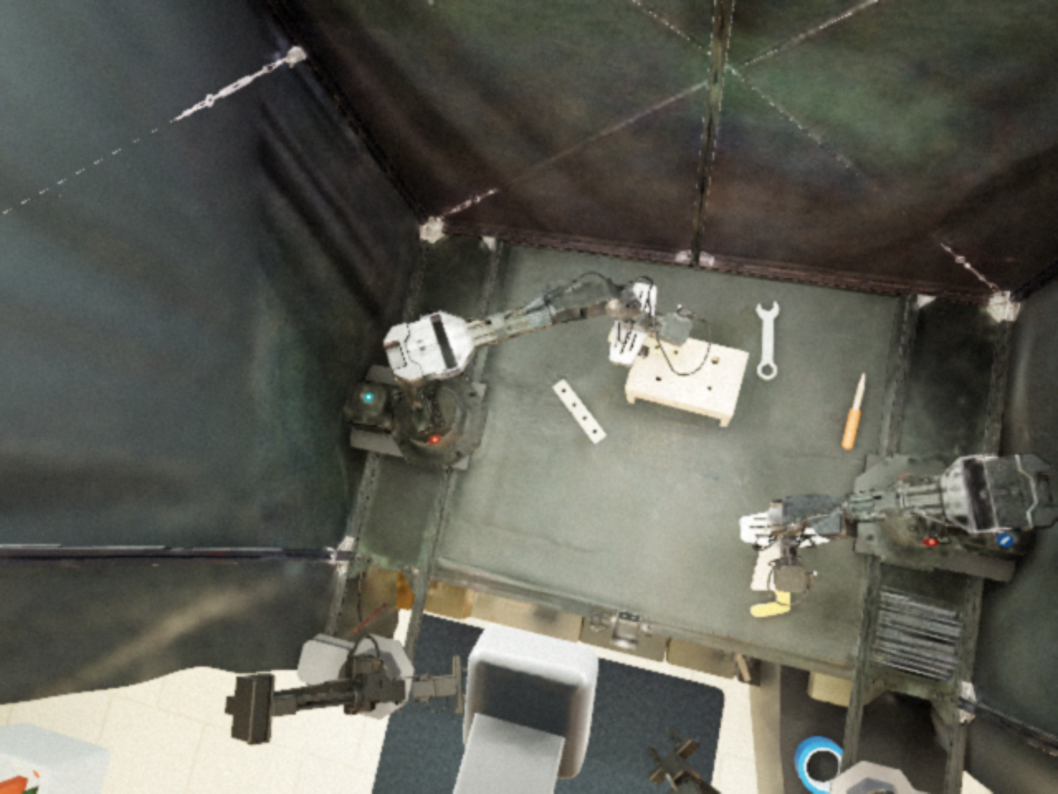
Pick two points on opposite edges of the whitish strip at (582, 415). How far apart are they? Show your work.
Real span ≈ 14.8 cm
Edges: (558, 383), (600, 439)
Span in the image = √((600 − 558)² + (439 − 383)²) = 70 px
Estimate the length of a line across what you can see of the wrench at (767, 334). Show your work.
Real span ≈ 14.4 cm
Edges: (767, 310), (767, 380)
Span in the image = 380 − 310 = 70 px
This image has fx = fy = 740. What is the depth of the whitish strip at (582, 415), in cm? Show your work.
Depth = focal length × real span / span in the image = 740 × 14.8 / 70 = 156.5 cm
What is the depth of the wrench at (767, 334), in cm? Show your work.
Depth = focal length × real span / span in the image = 740 × 14.4 / 70 = 152.2 cm
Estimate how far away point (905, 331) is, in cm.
144.8
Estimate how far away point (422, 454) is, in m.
1.549
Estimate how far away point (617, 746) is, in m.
2.096
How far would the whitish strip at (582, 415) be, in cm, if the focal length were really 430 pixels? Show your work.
Depth = focal length × real span / span in the image = 430 × 14.8 / 70 = 90.9 cm
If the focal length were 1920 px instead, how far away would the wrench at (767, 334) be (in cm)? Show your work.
Depth = focal length × real span / span in the image = 1920 × 14.4 / 70 = 395.0 cm
